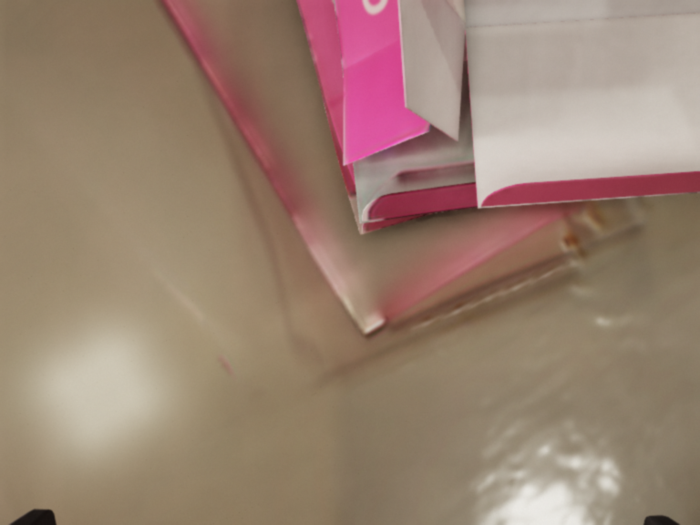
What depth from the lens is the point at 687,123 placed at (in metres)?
0.173

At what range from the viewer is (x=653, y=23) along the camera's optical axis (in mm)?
173

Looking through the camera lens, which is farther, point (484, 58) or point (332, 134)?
point (332, 134)

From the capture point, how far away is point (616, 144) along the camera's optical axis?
0.172 meters

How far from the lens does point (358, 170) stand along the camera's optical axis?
20.6cm

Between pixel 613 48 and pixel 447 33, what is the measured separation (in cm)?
4.6

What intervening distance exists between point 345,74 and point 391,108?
27 millimetres

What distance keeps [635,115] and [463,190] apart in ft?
0.161

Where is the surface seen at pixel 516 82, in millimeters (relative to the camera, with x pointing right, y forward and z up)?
(42, 172, 46)

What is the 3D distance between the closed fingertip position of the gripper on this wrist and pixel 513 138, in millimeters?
109

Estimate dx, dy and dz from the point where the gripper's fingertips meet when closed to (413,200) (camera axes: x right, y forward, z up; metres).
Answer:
(0.019, 0.093, 0.061)

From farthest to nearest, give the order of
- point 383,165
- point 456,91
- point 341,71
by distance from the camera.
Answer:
point 341,71
point 383,165
point 456,91

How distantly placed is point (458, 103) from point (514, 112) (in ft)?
0.050

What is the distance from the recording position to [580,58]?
0.172 metres

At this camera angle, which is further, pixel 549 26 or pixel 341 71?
pixel 341 71

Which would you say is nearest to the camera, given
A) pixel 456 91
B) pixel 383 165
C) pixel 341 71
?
pixel 456 91

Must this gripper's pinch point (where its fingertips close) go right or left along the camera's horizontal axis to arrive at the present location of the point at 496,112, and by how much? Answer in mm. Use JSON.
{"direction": "right", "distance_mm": 37}

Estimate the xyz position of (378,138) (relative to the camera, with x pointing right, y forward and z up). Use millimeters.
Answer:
(8, 190, 35)

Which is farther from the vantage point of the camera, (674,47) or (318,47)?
(318,47)

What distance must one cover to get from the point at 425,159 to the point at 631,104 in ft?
0.196

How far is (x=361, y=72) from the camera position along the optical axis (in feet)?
0.657

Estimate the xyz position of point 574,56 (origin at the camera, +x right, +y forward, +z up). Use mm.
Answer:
(57, 172, 52)

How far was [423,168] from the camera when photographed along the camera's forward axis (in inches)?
8.12

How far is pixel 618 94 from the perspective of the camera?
173 mm

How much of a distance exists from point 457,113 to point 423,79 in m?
0.024

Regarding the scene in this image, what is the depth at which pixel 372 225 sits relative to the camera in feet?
0.724
